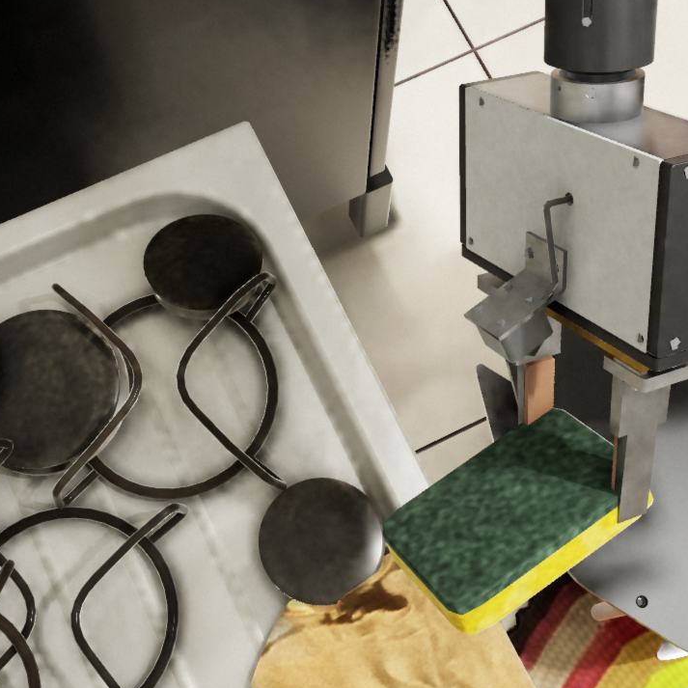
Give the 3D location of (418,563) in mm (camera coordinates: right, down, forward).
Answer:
(33, 98, 522)

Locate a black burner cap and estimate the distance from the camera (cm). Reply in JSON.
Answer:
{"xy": [217, 254], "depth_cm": 74.9}

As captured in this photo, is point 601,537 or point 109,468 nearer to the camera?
point 601,537

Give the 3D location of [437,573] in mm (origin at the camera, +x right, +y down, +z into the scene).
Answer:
(41, 101, 513)

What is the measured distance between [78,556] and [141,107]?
470 mm

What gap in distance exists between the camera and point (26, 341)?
735 mm

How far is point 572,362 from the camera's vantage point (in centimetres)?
127.3

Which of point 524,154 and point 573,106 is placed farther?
point 524,154

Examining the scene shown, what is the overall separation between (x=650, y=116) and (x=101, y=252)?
0.432 m

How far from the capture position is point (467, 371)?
1596mm

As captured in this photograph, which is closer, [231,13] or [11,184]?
[231,13]

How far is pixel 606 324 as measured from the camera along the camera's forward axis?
46.2 centimetres

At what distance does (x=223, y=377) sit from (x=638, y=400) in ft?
1.119

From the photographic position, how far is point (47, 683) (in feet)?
2.312

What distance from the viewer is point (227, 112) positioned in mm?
1126

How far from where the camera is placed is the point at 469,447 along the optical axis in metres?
1.567

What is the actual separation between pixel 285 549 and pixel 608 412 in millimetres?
639

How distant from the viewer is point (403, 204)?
1.663 metres
